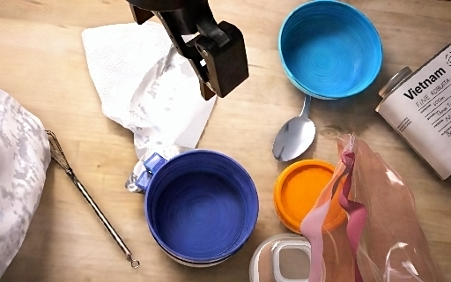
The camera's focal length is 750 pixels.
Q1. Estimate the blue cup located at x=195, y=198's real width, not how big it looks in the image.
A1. ~10.9 centimetres

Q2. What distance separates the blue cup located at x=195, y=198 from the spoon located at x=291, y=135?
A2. ~13.3 centimetres

